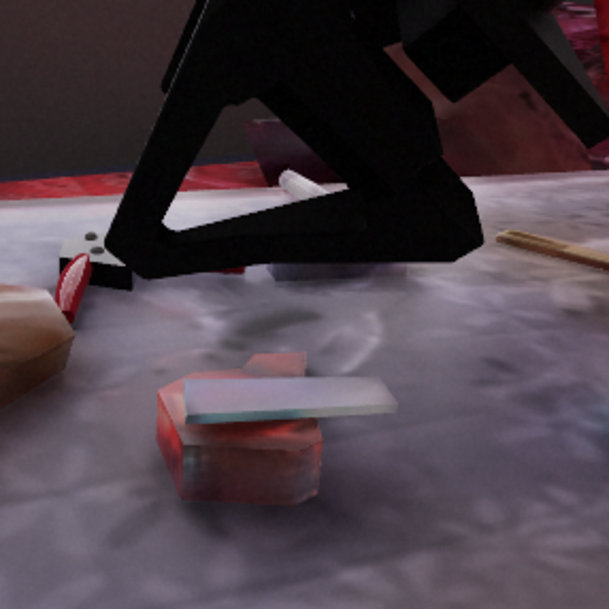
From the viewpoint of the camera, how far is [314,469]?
0.215m

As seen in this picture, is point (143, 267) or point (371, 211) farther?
point (143, 267)

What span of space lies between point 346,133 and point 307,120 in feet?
0.041

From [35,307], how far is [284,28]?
0.184 m

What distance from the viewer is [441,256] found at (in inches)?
5.61

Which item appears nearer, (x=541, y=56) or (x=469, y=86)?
(x=541, y=56)

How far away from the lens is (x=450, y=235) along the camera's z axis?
13.7 cm

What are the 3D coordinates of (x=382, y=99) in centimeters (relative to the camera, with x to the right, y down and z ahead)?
(1.2, -3.3, 12.0)

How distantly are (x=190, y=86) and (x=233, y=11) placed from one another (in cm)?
1.9

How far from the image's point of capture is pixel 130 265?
0.567 feet

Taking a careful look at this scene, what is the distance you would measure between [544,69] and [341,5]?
36 mm

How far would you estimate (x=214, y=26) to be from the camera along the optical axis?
112 millimetres

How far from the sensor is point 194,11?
0.205 m

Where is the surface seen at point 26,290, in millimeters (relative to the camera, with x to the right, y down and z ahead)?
(-104, -5, 272)

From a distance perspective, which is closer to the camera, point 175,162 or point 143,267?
point 175,162

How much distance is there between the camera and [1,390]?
0.234m

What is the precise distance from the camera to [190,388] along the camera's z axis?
21.8 cm
